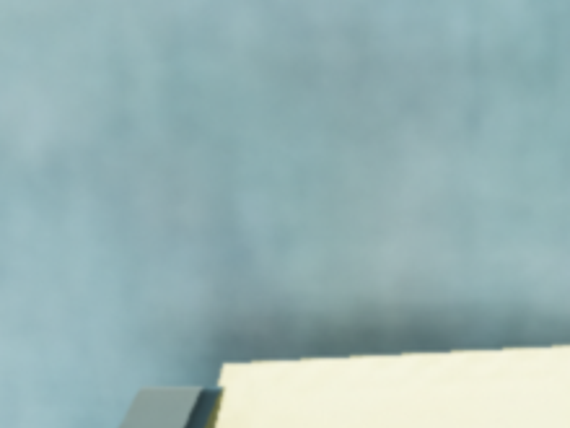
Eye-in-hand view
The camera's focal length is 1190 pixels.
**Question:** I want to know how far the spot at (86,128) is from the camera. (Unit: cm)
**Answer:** 11.3 centimeters.

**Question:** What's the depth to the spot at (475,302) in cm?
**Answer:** 11.4 centimeters.

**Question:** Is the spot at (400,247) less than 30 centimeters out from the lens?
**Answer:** Yes.

